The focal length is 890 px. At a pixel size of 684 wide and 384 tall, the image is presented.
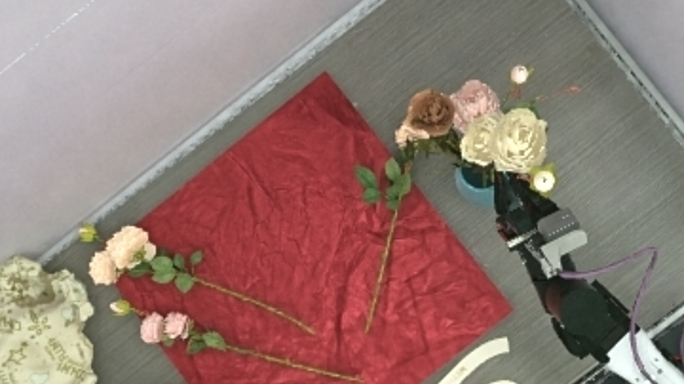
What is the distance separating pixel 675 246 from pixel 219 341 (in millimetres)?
783

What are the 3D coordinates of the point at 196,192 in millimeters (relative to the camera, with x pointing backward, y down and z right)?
(-1572, 2, -249)

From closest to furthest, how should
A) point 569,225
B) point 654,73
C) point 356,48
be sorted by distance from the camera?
1. point 569,225
2. point 654,73
3. point 356,48

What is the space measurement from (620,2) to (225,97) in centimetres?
67.7

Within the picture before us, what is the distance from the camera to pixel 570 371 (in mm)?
1440

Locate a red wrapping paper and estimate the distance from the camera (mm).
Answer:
(293, 234), 1537 mm

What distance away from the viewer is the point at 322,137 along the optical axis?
1535 mm

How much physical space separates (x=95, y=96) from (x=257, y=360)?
1.822 ft

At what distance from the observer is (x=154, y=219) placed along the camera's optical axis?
158.4cm

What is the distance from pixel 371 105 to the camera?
1.523 metres

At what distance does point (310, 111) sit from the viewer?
1.540 m

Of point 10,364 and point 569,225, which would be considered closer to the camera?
point 569,225

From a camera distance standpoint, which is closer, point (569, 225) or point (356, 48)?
point (569, 225)

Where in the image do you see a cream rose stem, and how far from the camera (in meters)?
[485, 135], 0.949 meters

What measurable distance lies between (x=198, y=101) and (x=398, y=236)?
0.397 meters

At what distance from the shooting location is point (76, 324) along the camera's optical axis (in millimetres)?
1571

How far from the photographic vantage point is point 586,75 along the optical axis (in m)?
1.455

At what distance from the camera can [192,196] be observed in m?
1.573

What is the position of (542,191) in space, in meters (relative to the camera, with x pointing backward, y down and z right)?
(-0.898, -0.001, 0.207)

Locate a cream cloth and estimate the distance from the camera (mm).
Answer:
(31,339), 1523 mm
